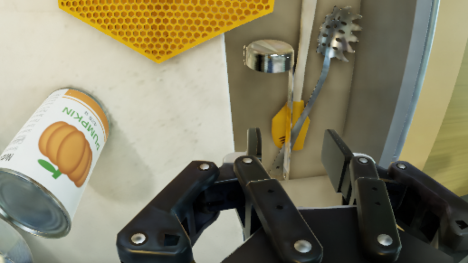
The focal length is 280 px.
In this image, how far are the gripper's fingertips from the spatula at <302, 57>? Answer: 26.7 cm, roughly.
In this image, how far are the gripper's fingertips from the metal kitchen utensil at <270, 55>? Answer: 21.0 cm, roughly.
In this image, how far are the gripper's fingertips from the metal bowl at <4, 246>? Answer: 44.1 cm, roughly.
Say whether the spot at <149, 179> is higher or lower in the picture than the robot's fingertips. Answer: In the picture, the spot at <149, 179> appears lower than the robot's fingertips.
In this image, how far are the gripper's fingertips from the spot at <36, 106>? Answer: 24.6 cm, roughly.
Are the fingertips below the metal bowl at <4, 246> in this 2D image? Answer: No.
